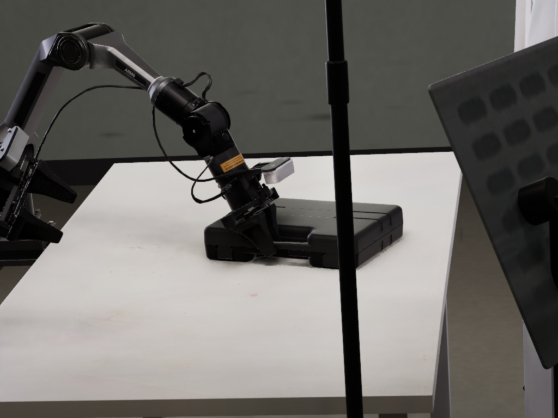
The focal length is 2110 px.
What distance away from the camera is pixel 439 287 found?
3229 mm

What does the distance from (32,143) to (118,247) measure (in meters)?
0.245

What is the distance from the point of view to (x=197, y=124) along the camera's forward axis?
3348mm

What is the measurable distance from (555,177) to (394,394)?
0.592 meters

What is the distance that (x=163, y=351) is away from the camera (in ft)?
9.844

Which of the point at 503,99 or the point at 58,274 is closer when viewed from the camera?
the point at 503,99

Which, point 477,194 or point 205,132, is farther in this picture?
point 205,132

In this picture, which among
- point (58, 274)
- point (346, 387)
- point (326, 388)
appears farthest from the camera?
point (58, 274)

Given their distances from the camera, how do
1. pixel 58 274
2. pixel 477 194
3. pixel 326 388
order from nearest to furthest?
1. pixel 477 194
2. pixel 326 388
3. pixel 58 274

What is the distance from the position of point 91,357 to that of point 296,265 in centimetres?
50.8

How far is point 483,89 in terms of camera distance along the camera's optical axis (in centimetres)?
220.7

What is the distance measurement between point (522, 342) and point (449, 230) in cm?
178.9

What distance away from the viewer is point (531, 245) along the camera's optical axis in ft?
7.146

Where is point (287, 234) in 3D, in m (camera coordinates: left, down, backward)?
(-0.014, 0.041, -3.414)

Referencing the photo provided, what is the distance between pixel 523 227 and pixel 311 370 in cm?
76.4

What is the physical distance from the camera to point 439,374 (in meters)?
4.089

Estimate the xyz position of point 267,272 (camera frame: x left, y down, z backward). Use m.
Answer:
(0.019, 0.101, -3.362)

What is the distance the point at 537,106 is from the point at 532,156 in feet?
0.239

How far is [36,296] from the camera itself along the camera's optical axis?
330.4cm

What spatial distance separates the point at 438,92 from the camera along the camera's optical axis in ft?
6.990

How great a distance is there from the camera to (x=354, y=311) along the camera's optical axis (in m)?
2.320

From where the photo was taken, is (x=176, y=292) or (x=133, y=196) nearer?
(x=176, y=292)

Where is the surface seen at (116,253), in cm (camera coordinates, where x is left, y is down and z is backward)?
(27.2, 7.5, -352.2)
